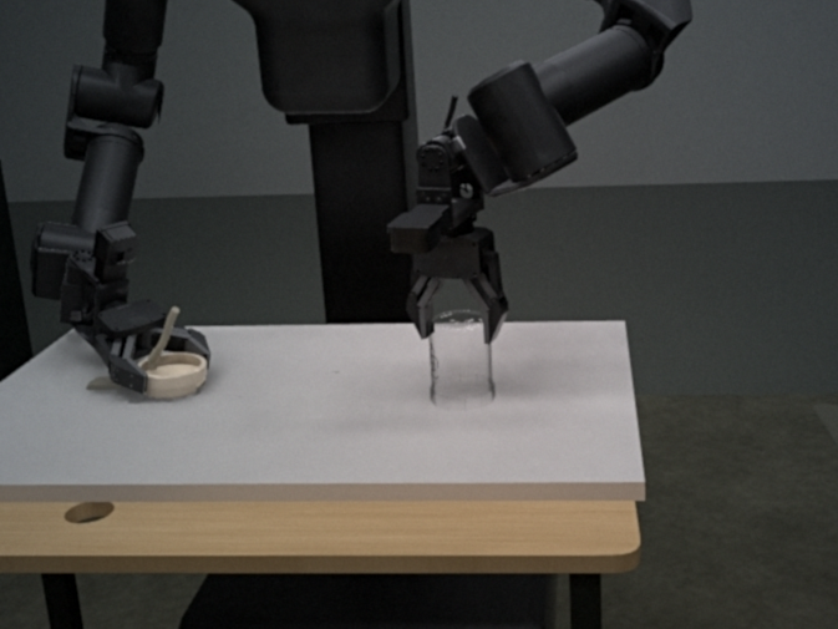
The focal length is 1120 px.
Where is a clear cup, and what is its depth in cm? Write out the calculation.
Pixel: (465, 349)
Edge pixels: (460, 310), (462, 410)
Apparent size = √((462 − 460)² + (410 − 310)²) = 100 px
Physical size ≈ 11.7 cm
Depth = focal length × physical size / apparent size = 1120 × 11.7 / 100 = 131.0 cm
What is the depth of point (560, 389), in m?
1.320
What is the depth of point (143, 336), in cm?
140.8
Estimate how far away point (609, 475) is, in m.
1.100
